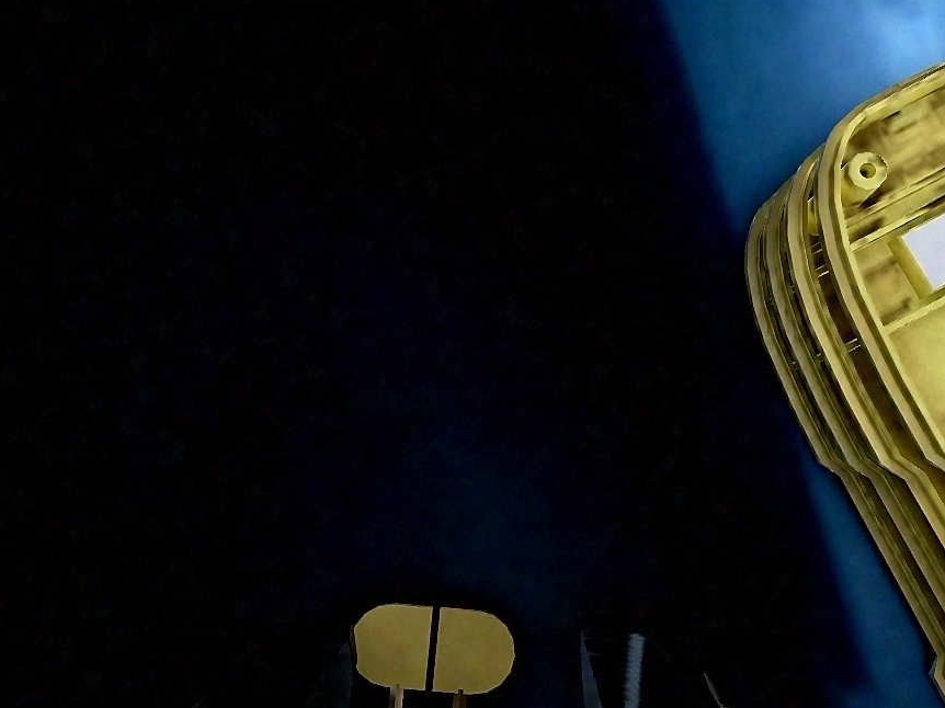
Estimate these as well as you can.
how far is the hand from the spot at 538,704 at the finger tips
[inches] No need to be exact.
About 1 inch from the spot at 538,704.
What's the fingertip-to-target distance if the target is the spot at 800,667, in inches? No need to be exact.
It measures 2 inches.
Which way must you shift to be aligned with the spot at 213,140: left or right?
Should be left.
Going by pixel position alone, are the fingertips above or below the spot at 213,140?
In the 2D image, the fingertips are below the spot at 213,140.
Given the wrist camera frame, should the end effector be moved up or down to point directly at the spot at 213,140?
Move up in the image.
